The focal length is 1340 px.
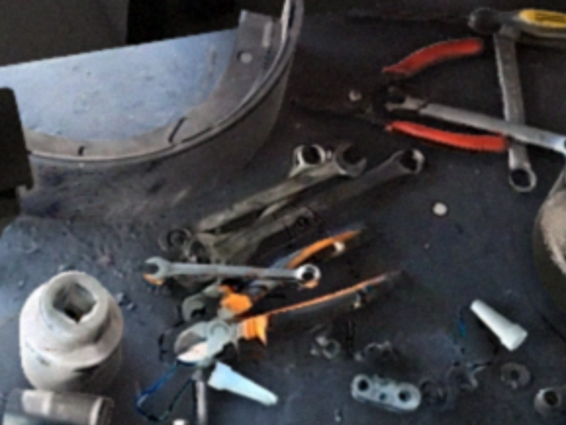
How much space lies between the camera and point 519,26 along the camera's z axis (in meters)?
1.02

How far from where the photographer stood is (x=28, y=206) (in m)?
0.90

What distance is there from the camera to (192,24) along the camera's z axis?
1.62 metres

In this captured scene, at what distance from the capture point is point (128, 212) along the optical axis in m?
0.91

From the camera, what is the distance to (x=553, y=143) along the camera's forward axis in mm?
982

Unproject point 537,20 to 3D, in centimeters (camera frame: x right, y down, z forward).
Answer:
(18.5, -14.1, 101.5)

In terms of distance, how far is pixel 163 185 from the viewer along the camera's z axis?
892 mm

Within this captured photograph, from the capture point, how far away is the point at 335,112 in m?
0.98

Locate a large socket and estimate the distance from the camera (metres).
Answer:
[69,337], 0.789 metres

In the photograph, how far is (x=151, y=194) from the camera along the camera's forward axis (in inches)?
35.38
